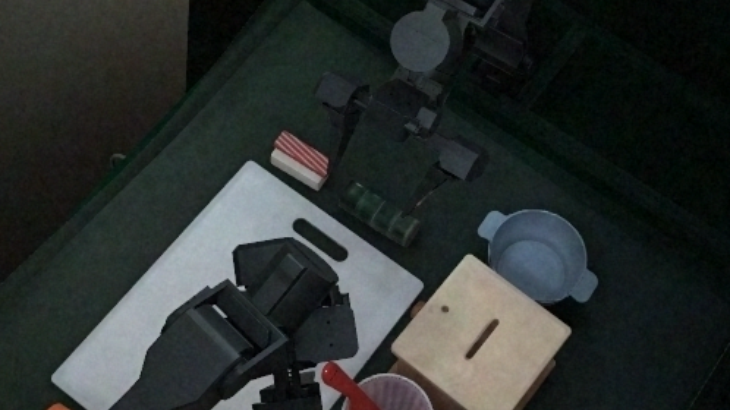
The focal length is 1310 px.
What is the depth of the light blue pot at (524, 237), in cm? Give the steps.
Physical size ≈ 15.6 cm
Opposite edges: (488, 214), (592, 292)
Size in pixels = √((592 - 488)² + (292 - 214)²) = 130 px
Distance from the camera = focal length · physical size / size in pixels = 1310 · 15.6 / 130 = 157.2 cm
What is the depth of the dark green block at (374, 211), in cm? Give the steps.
Physical size ≈ 10.5 cm
Opposite edges: (343, 191), (414, 236)
Size in pixels = √((414 - 343)² + (236 - 191)²) = 84 px
Distance from the camera = focal length · physical size / size in pixels = 1310 · 10.5 / 84 = 163.8 cm
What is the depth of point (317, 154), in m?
1.660
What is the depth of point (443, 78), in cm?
130.6
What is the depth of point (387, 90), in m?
1.283
